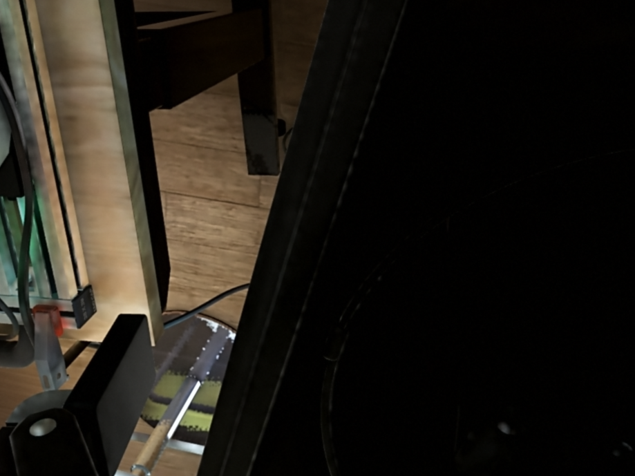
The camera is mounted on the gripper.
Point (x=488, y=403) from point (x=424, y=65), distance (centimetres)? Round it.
7
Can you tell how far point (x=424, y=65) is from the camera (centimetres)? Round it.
10
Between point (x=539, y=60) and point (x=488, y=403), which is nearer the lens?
point (x=539, y=60)
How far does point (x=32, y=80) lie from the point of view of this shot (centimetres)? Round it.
58
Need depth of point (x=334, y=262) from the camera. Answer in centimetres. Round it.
13
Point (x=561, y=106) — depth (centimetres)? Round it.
11
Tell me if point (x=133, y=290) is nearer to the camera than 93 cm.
Yes.
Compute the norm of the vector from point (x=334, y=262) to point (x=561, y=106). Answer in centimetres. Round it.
5
